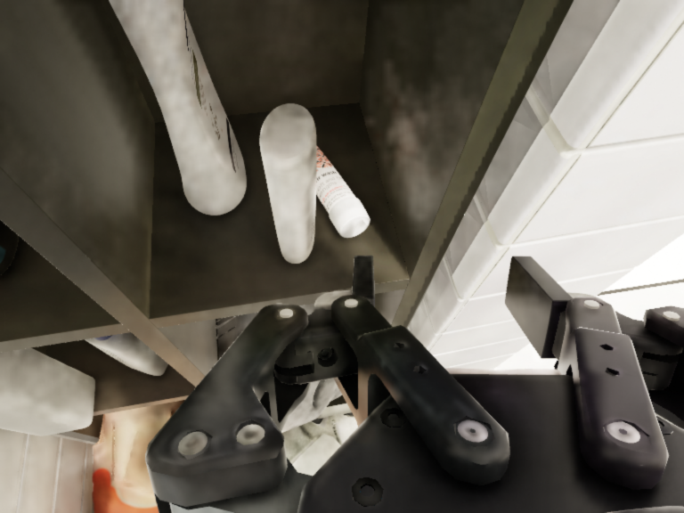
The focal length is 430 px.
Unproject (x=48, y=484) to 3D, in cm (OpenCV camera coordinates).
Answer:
(-37.3, 28.9, 54.3)

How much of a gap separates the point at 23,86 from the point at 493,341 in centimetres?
41.2

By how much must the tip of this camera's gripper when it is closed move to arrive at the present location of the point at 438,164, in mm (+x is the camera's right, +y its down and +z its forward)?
(16, -60, 67)

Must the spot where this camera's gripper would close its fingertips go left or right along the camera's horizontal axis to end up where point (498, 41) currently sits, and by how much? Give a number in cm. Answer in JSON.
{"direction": "right", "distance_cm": 2.1}

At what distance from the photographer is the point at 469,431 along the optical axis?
0.072 meters

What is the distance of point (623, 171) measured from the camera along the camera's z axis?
0.189m

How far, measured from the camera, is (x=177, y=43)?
0.216 metres

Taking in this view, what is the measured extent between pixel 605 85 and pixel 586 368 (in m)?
0.106

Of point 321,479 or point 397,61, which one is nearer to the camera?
point 321,479

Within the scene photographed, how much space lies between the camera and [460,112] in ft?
0.668

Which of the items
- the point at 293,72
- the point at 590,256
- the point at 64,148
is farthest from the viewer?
the point at 293,72

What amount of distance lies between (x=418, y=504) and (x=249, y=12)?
35.2 centimetres

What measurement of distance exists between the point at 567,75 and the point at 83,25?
0.274 meters

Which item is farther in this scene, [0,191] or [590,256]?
[590,256]

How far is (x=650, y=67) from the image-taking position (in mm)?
136

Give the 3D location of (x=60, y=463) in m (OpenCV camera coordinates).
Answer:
(-0.378, 0.278, 0.574)

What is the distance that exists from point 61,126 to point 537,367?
38.42 inches

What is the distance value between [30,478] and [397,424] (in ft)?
2.035

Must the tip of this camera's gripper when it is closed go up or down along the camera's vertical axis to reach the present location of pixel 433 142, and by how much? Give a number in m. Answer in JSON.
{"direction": "up", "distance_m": 0.073}

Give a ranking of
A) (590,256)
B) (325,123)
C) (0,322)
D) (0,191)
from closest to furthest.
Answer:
(0,191), (590,256), (0,322), (325,123)

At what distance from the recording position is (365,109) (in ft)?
1.307

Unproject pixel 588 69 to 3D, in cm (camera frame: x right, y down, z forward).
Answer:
(8.7, -6.6, 15.0)

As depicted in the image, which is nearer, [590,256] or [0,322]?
[590,256]

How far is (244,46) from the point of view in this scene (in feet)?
1.142

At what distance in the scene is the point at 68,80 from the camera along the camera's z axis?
23.1 centimetres

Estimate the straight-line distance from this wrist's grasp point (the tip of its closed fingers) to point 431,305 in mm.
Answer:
192

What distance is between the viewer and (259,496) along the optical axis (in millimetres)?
76
